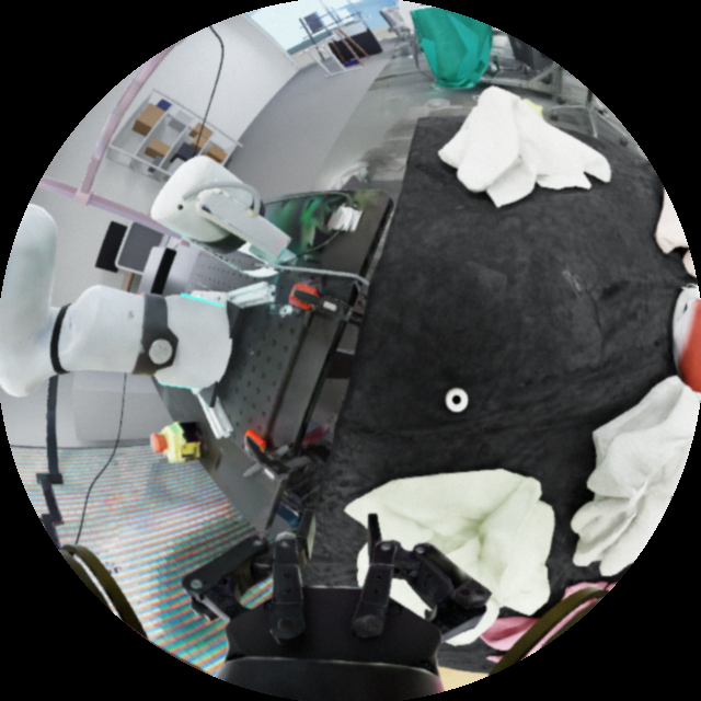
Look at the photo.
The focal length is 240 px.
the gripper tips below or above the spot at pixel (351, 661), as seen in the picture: Above
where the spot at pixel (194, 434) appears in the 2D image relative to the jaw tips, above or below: Above
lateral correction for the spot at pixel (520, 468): Right by 16 centimetres
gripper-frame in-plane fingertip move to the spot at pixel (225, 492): Left by 25 centimetres / down by 13 centimetres
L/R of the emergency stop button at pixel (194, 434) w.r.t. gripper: Left
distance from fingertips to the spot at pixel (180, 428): 41 centimetres
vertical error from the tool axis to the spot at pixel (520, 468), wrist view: Up by 2 centimetres
